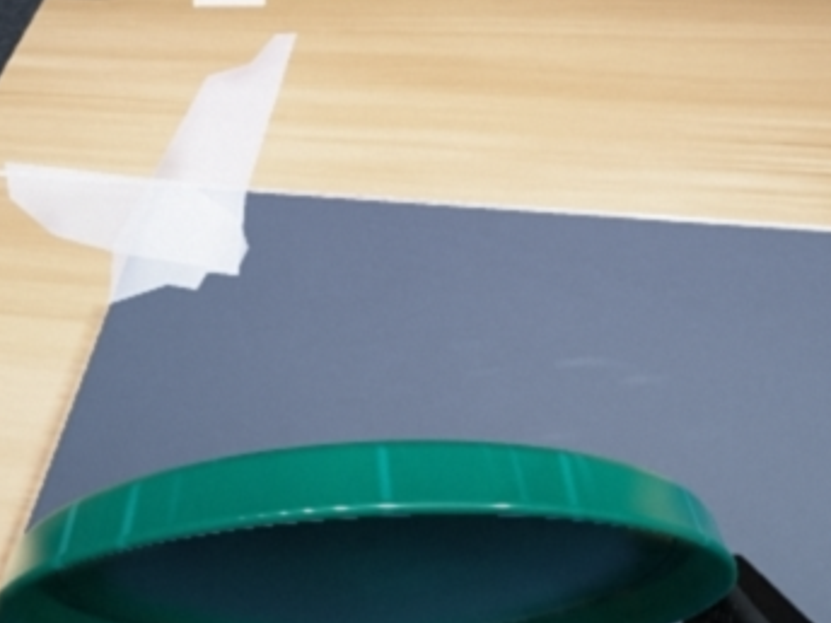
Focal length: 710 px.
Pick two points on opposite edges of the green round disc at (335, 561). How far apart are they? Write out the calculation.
True size ~ 6.7 cm
Edges: (2, 580), (722, 540)
Size in the image = sqrt((722 - 2)**2 + (580 - 540)**2) = 721 px
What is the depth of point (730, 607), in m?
0.086
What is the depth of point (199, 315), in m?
0.230
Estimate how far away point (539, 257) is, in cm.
22.4
